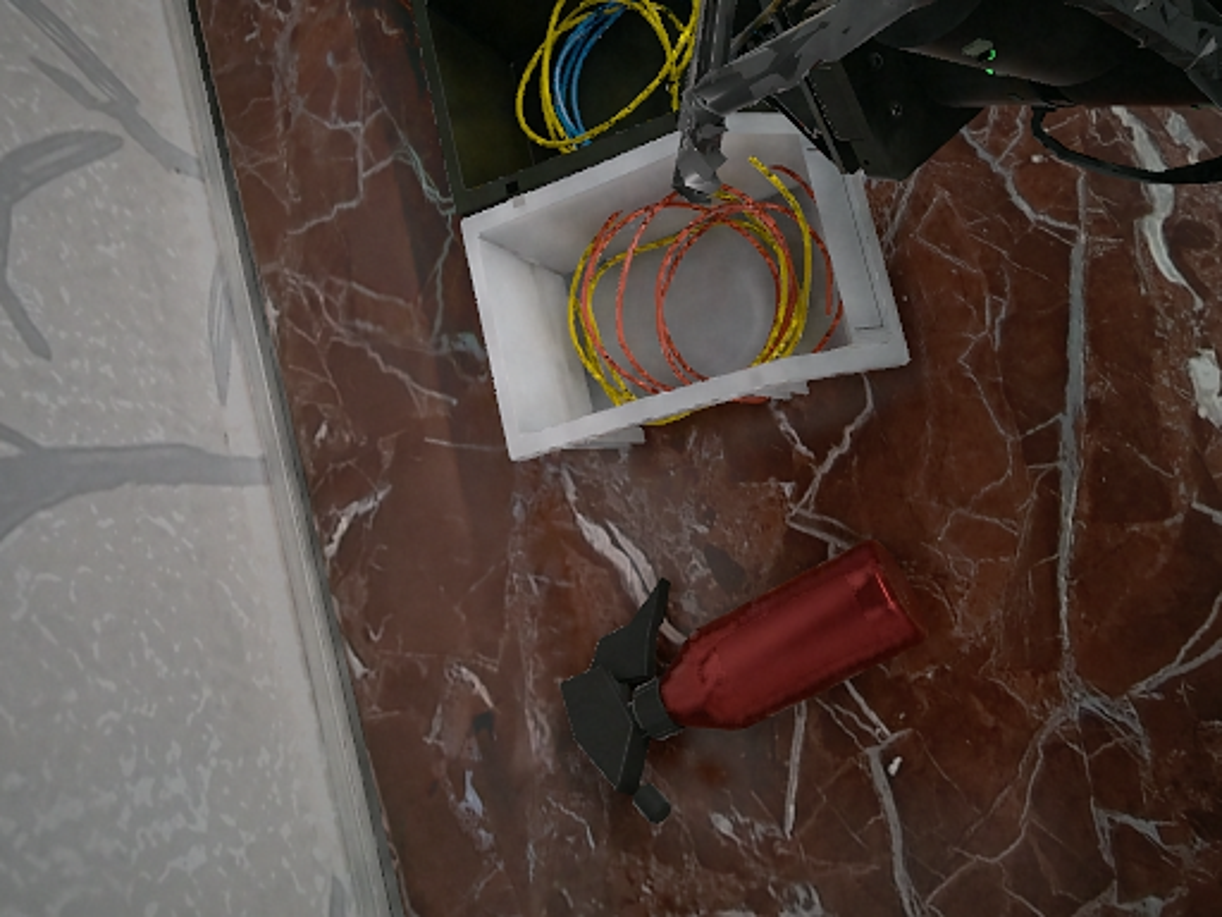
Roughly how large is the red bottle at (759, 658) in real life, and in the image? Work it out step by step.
Real size ≈ 12.5 cm
Edge pixels: (663, 707), (909, 584)
Apparent size = sqrt((909 - 663)^2 + (707 - 584)^2) = 275 px
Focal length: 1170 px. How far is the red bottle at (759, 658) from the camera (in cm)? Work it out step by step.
Depth = focal length * real size / apparent size = 1170 * 12.5 / 275 = 53.2 cm
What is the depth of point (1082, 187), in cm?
52.1
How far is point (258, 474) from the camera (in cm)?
71.9
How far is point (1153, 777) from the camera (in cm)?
49.6
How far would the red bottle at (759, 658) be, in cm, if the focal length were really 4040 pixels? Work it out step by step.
Depth = focal length * real size / apparent size = 4040 * 12.5 / 275 = 183.6 cm
